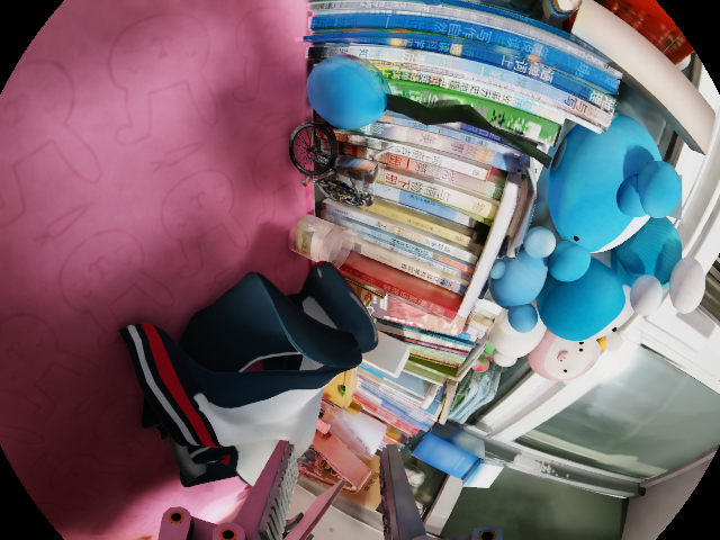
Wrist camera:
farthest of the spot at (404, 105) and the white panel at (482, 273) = The white panel at (482, 273).
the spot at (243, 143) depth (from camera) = 8.4in.
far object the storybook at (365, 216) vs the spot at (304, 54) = The storybook at (365, 216).
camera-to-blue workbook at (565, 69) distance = 4.7in.
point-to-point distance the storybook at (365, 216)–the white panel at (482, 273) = 6.6in.
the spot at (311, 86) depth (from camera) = 7.5in.
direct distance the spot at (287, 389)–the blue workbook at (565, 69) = 15.2in.
